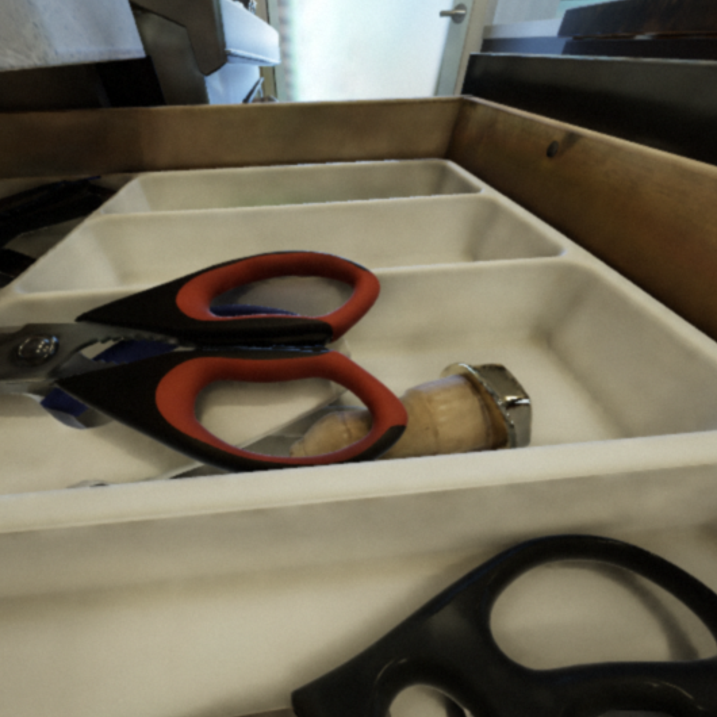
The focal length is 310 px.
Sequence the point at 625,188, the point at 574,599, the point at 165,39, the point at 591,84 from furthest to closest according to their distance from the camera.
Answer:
the point at 165,39, the point at 591,84, the point at 625,188, the point at 574,599

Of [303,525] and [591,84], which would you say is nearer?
[303,525]

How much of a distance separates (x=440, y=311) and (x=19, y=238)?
368 mm

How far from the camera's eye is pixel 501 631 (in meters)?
0.10

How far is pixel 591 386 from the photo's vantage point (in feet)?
0.52

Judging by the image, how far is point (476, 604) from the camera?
0.09 metres

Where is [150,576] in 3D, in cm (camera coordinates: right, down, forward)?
(-6.3, 6.4, 8.6)

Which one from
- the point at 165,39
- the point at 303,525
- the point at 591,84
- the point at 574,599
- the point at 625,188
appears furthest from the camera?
the point at 165,39

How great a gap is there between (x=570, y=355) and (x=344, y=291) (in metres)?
0.12

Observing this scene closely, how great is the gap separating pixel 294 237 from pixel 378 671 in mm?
214

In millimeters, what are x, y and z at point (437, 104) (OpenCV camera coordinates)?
(61, -220, 264)

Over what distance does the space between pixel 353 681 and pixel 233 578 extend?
4.3cm

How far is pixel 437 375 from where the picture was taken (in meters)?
0.16

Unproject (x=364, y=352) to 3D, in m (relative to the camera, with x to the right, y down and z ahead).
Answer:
(-0.001, -0.005, 0.168)

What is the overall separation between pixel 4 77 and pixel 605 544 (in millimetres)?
453

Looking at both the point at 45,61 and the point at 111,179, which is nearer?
the point at 45,61

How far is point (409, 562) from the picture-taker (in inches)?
4.12

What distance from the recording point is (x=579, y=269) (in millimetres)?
158

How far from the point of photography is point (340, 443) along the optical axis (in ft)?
0.34

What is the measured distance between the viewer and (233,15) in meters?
0.24

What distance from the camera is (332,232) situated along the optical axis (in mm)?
211

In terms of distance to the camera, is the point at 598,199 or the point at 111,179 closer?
the point at 598,199

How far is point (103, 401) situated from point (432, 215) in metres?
0.22
